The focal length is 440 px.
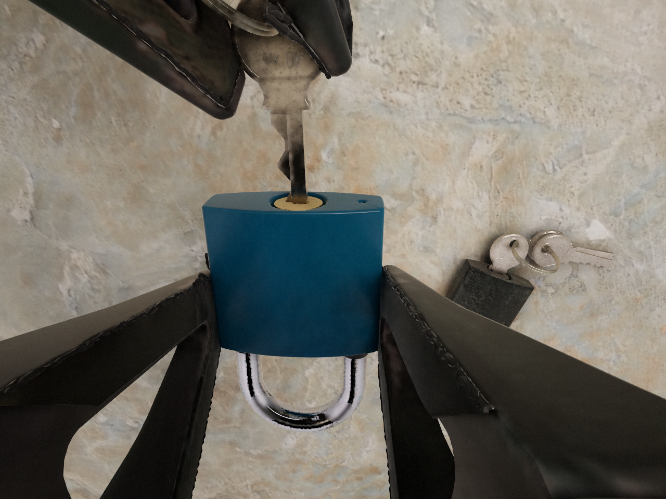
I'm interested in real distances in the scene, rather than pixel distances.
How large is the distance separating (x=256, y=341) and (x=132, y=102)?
12.1cm

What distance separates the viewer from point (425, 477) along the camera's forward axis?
3.03 inches

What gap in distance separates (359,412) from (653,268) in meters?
0.159

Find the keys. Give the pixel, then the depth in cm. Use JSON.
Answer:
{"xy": [543, 246], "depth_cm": 19.2}

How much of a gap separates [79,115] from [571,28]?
18.7 cm

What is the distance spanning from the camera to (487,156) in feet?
0.589

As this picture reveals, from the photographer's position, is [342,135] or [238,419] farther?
[238,419]

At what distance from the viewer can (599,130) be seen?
6.92 inches

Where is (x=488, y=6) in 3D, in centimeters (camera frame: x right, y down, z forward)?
(5.5, -8.6, 15.7)

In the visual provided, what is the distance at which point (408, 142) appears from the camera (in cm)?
17.7

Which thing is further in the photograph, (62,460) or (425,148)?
(425,148)

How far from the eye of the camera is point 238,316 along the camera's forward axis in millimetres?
96

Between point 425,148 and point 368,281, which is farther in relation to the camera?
point 425,148

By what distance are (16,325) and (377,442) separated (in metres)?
0.194

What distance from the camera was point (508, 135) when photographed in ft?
0.578

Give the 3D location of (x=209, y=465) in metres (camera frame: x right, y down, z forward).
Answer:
(-0.071, 0.124, 0.253)

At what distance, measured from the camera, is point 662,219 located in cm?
19.2

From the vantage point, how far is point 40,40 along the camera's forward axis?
160 millimetres

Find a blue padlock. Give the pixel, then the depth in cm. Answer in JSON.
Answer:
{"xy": [263, 289], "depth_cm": 9.2}
